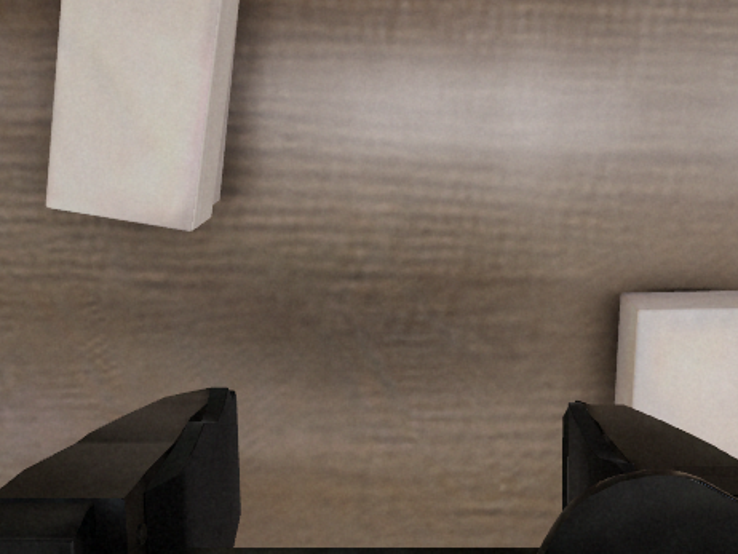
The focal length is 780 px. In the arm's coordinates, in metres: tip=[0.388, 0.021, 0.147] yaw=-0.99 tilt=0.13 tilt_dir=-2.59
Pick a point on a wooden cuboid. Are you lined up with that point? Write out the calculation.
Wooden cuboid: pixel (138, 136)
Where the gripper would land: (402, 343)
Offset right in the image ≈ -0.049 m
Offset up in the image ≈ 0.051 m
Image right, in the arm's axes = (cos(yaw), sin(yaw)) = (cos(-0.99), sin(-0.99)) = (0.549, -0.836)
Image up, in the arm's axes = (-sin(yaw), cos(yaw)) = (0.836, 0.549)
Move = offset right × image right + offset up × image up = -0.049 × (0.549, -0.836) + 0.051 × (0.836, 0.549) = (0.016, 0.069) m
Goal = tip + move = (0.388, 0.021) + (0.016, 0.069) = (0.404, 0.090) m
Length of the move = √(0.016² + 0.069²) = 0.071 m
Lined up (within 0.02 m)? 0.071 ≥ 0.02, so no
